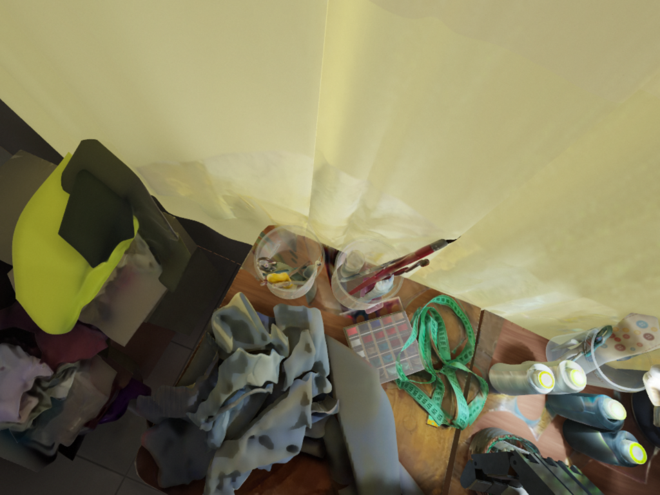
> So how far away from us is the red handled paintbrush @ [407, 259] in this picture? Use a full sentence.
The distance between the lens and the red handled paintbrush @ [407, 259] is 49.7 centimetres.
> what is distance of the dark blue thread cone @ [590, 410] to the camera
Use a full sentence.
Measured from the camera, the dark blue thread cone @ [590, 410] is 48.9 centimetres away.
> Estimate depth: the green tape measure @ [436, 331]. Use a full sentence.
Seen from the camera, the green tape measure @ [436, 331] lies at a depth of 58.5 centimetres.
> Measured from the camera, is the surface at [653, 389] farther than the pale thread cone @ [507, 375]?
No
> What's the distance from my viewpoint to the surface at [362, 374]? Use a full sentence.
The distance from the camera to the surface at [362, 374] is 48.7 centimetres.
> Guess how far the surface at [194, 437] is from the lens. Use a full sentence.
Looking through the camera, the surface at [194, 437] is about 47.9 centimetres away.
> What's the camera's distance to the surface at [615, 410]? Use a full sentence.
The camera sees the surface at [615, 410] at a depth of 47.6 centimetres.
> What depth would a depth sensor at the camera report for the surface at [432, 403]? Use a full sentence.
The surface at [432, 403] lies at roughly 54.5 centimetres from the camera.
